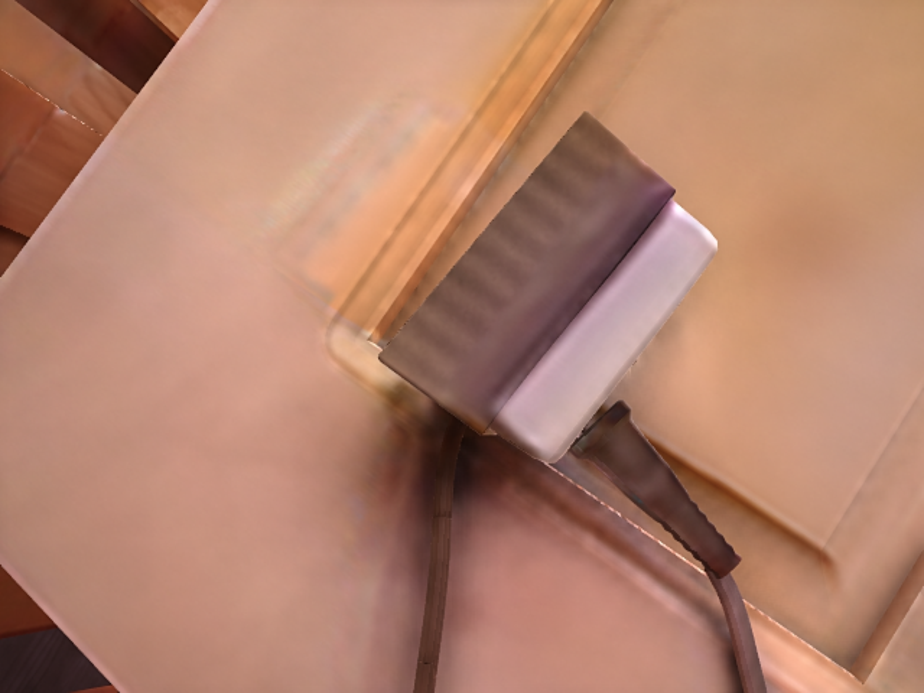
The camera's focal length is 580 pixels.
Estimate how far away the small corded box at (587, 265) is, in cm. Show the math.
Real span ≈ 8.2 cm
Endpoints: (459, 418), (662, 177)
Apparent span = sqrt((662 - 459)^2 + (418 - 177)^2) = 315 px
Distance = focal length * real span / apparent span = 580 * 8.2 / 315 = 15.1 cm
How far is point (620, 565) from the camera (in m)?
0.17
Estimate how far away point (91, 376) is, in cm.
21.5
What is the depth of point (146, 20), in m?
0.75
